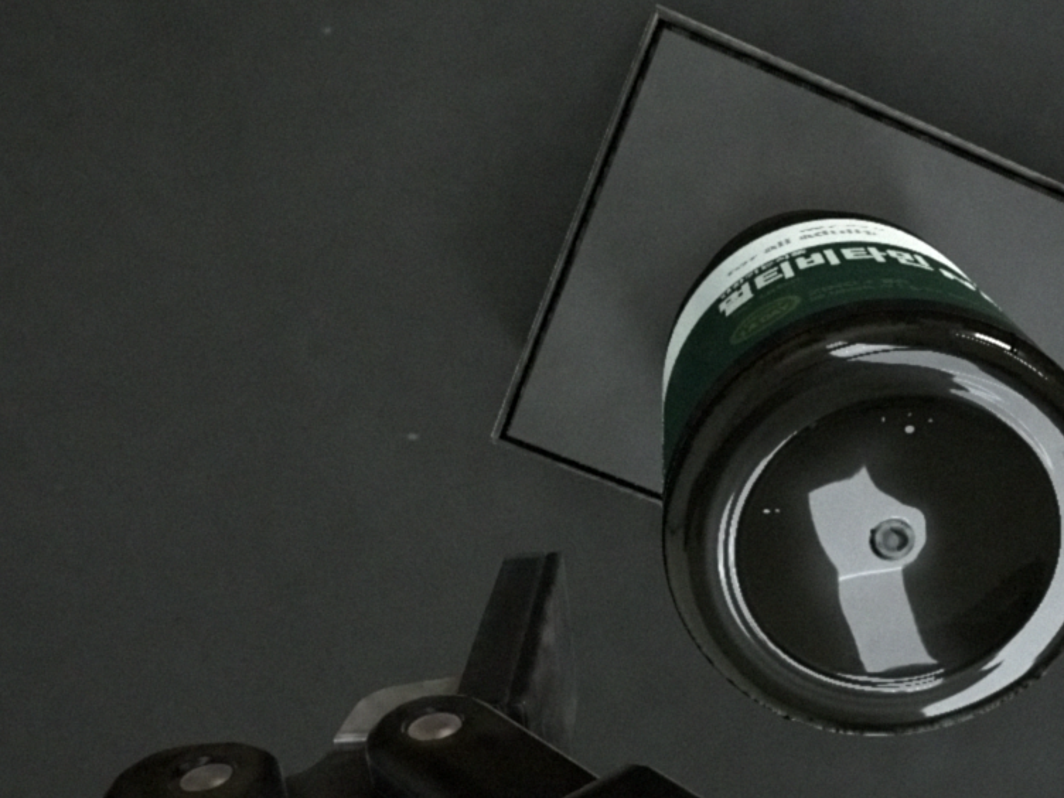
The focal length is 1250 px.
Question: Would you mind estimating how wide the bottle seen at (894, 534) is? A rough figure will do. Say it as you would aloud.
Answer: Six centimetres.

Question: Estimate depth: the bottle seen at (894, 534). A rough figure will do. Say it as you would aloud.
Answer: Seventeen centimetres.

